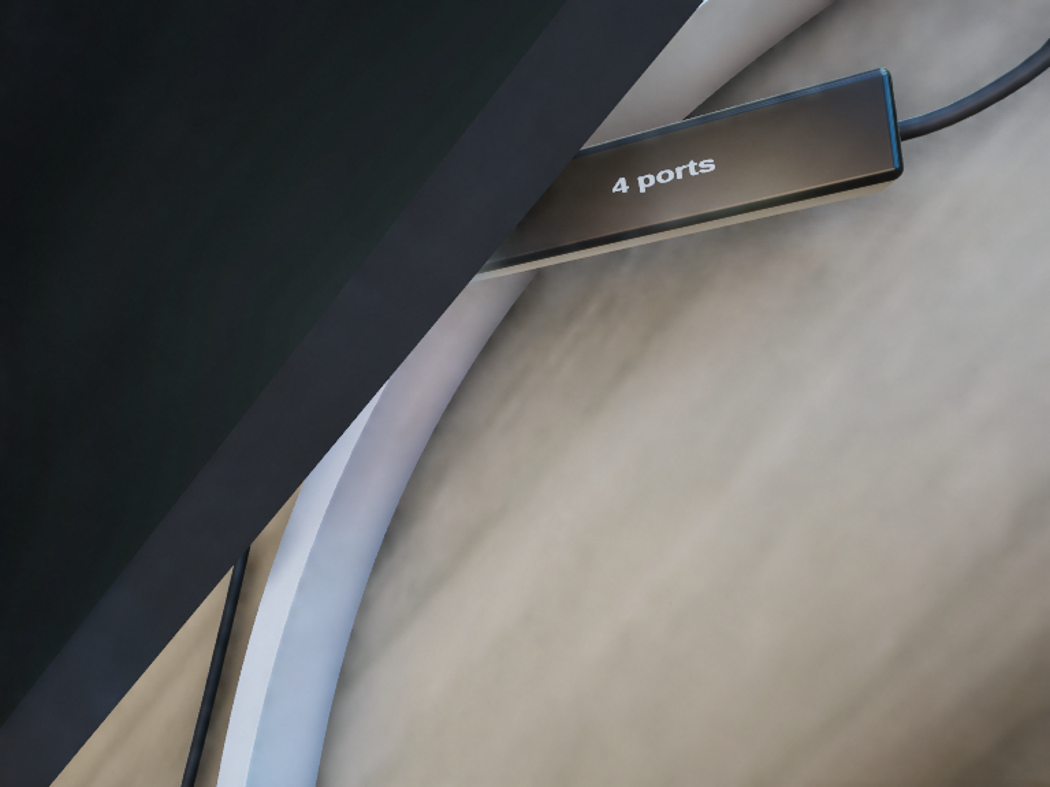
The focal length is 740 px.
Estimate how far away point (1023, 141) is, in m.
0.140
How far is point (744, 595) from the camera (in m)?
0.145
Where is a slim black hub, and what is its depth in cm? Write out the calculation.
Location: (606, 189)
Endpoints: (667, 125), (693, 233)
Apparent size = sqrt((693 - 667)^2 + (233 - 125)^2) = 111 px
Actual size: about 2.2 cm
Depth = focal length * actual size / apparent size = 740 * 2.2 / 111 = 14.7 cm
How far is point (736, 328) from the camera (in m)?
0.160
